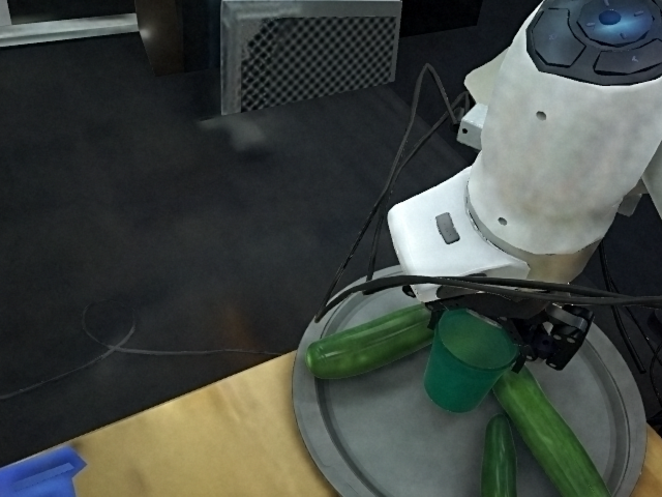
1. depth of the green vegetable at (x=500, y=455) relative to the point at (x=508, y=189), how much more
23.0 cm
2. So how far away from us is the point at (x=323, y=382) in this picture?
64.8 cm
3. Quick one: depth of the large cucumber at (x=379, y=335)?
64.2 cm
